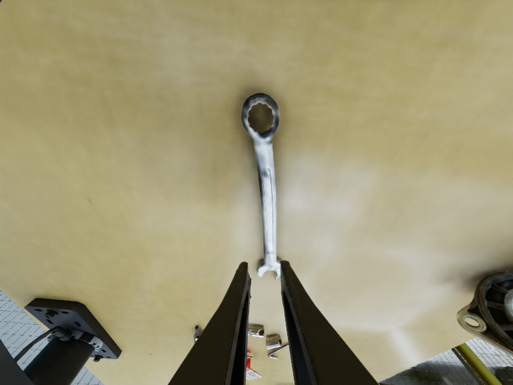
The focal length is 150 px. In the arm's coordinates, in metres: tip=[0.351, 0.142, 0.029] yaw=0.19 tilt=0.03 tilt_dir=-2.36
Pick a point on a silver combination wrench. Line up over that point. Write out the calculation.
Silver combination wrench: pixel (265, 144)
Where the gripper would land: (263, 227)
Gap right in the picture ≈ 0.004 m
Gap up in the picture ≈ 0.072 m
Picture right, in the arm's axes = (cos(yaw), sin(yaw)) = (cos(0.19), sin(0.19)) = (0.982, 0.189)
Picture up, in the arm's axes = (-sin(yaw), cos(yaw)) = (-0.189, 0.982)
Move = gap right × picture right + gap up × picture up = 0.004 × (0.982, 0.189) + 0.072 × (-0.189, 0.982) = (-0.010, 0.071) m
Target = tip + move = (0.351, 0.142) + (-0.010, 0.071) = (0.341, 0.213) m
Length of the move = √((-0.010)² + 0.071²) = 0.072 m
Lined up before the move (within 0.02 m)? 0.072 ≥ 0.02, so no
